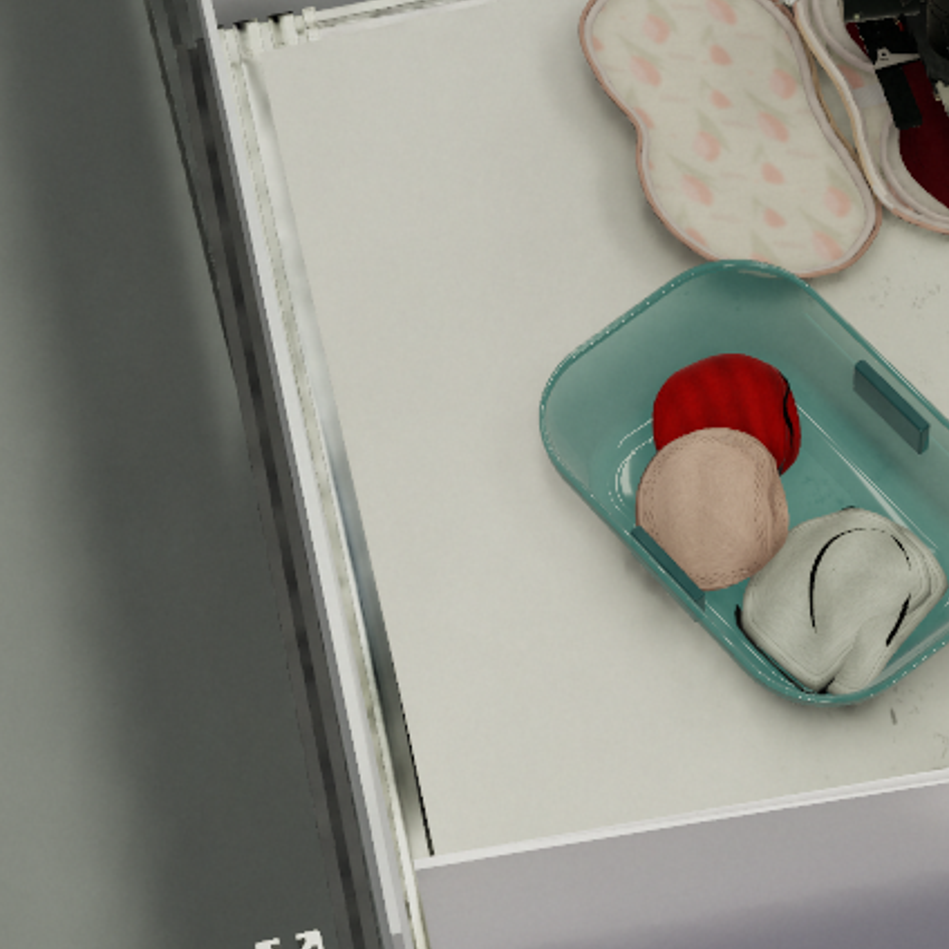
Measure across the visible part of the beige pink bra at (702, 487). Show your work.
Physical size ≈ 11.7 cm
Edges: (662, 447), (772, 557)
Size in the image = √((772 − 662)² + (557 − 447)²) = 156 px
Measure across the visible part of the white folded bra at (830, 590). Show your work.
Physical size ≈ 11.3 cm
Edges: (781, 550), (899, 647)
Size in the image = √((899 − 781)² + (647 − 550)²) = 153 px
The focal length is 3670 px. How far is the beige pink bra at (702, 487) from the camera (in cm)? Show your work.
Depth = focal length × physical size / size in the image = 3670 × 11.7 / 156 = 275.2 cm
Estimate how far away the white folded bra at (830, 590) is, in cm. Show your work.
Depth = focal length × physical size / size in the image = 3670 × 11.3 / 153 = 271.1 cm
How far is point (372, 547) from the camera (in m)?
2.830
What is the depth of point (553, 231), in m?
2.958
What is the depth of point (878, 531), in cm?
275.1
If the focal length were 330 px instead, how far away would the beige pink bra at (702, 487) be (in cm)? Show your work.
Depth = focal length × physical size / size in the image = 330 × 11.7 / 156 = 24.7 cm
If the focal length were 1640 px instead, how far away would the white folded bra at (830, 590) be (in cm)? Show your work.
Depth = focal length × physical size / size in the image = 1640 × 11.3 / 153 = 121.1 cm
